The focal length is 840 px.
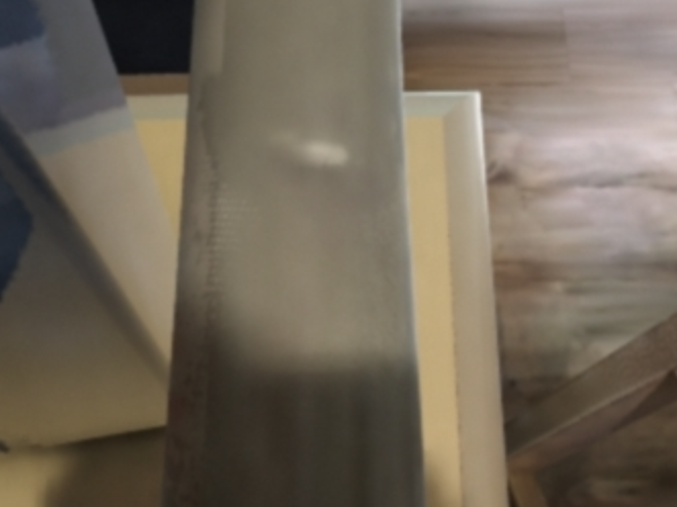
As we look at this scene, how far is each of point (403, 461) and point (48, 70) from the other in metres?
0.13

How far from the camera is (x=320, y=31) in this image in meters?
0.17

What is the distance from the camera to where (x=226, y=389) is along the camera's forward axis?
139mm

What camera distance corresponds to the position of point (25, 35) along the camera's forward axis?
18.6 cm

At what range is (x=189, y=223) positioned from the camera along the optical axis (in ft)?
0.53

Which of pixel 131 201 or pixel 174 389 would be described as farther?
pixel 131 201

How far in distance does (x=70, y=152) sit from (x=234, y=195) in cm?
7.8

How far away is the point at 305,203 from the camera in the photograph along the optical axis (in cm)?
15.0

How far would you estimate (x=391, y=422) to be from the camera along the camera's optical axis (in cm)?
14.1

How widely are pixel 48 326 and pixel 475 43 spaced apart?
52.28 inches

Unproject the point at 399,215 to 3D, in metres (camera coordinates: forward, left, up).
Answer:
(0.162, -0.012, 0.007)

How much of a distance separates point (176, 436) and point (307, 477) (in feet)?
0.09

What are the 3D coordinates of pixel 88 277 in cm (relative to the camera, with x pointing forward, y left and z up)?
(22.9, 6.9, -0.7)

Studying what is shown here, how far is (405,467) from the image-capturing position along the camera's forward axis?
0.461 feet

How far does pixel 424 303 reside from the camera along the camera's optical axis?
46.8 cm
